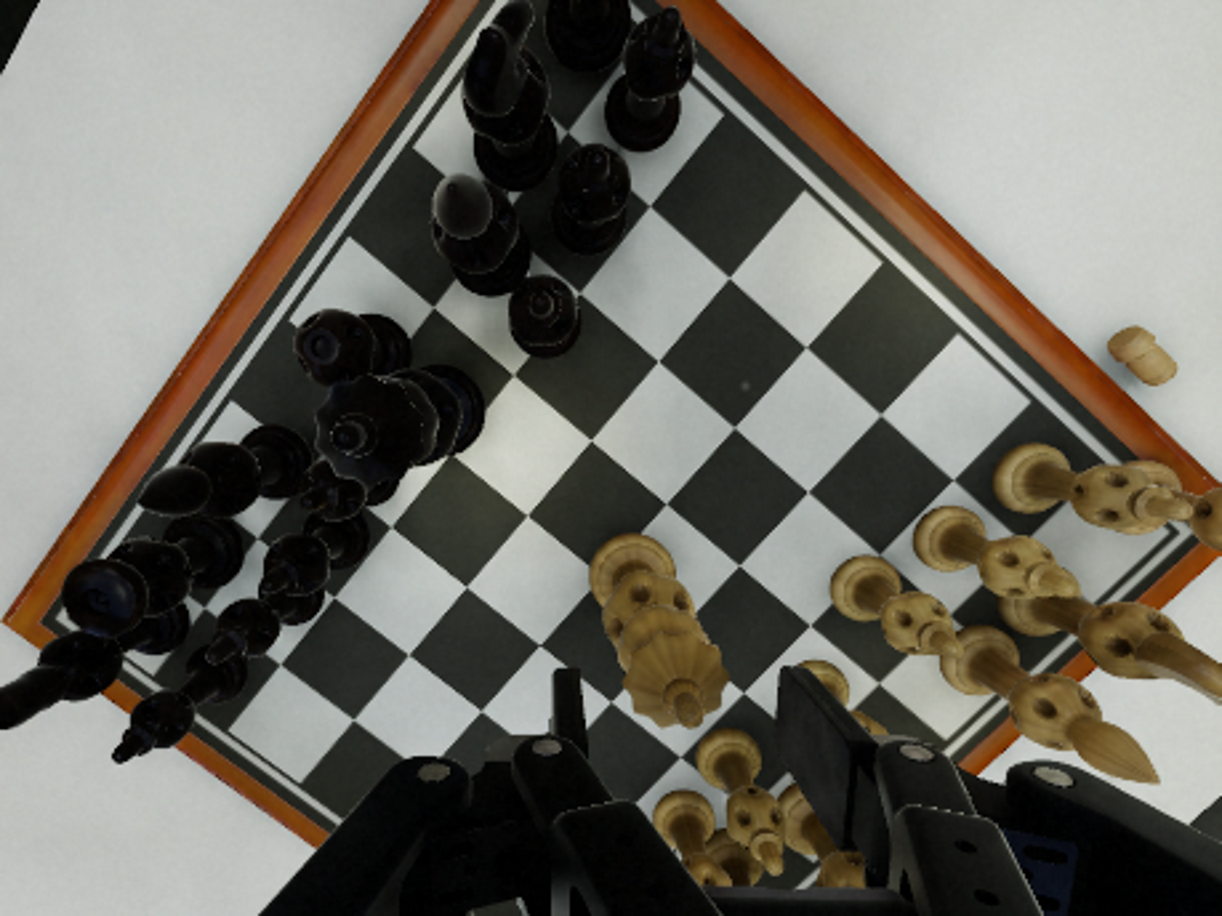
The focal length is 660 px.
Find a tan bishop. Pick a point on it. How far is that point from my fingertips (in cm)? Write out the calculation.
Where the fingertips would meet: pixel (675, 699), depth ≈ 16.0 cm
Tan bishop: pixel (1050, 717), depth ≈ 22.1 cm
Forward = object depth − fingertip depth = 22.1 − 16.0 = 6.1 cm
Right of the fingertips ≈ 13.8 cm
Down from the fingertips ≈ 2.4 cm
Straight-line distance = √(forward² + right² + down²) = √(6.1² + 13.8² + 2.4²) = 15.3 cm
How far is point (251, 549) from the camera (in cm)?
27.4
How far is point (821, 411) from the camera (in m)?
0.256
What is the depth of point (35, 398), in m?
0.278
